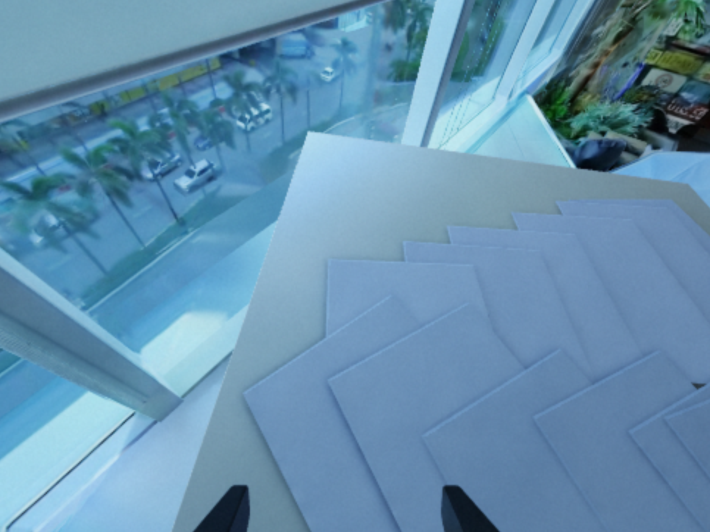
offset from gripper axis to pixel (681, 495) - Right: 33.0 cm; down: 21.1 cm
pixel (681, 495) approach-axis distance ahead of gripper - 18.9 cm
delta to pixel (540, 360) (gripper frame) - Right: 24.1 cm; down: 12.2 cm; forward: 28.1 cm
